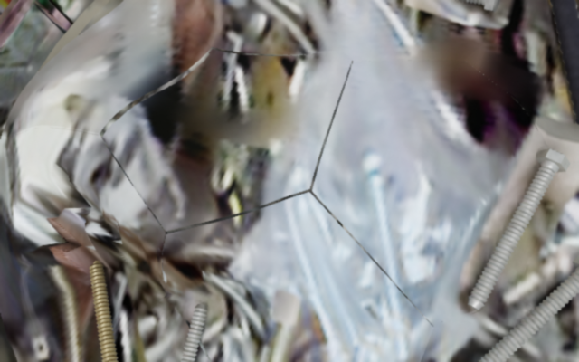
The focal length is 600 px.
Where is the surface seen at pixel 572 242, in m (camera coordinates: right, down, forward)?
(0.071, 0.015, 0.151)

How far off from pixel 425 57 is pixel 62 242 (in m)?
0.121

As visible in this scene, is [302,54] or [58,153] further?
[302,54]

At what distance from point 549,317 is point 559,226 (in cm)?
2.4

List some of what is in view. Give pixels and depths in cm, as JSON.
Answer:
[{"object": "loose bolt", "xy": [500, 356], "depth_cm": 14.2}]

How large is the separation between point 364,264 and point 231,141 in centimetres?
5.0

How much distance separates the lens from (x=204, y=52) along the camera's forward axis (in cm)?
18.3

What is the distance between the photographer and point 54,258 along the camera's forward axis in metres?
0.173

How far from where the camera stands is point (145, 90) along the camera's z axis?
0.168 metres

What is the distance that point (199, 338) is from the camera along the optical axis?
0.166 meters

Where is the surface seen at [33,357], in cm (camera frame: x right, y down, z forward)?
(-7.3, 5.1, 17.1)

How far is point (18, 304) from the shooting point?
0.560ft

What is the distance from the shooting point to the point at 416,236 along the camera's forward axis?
0.150m

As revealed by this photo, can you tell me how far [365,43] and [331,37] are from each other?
11 millimetres

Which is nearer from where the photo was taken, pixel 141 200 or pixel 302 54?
pixel 141 200

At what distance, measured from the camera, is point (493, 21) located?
17.7 cm

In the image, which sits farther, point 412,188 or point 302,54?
point 302,54

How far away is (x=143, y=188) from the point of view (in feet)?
0.516
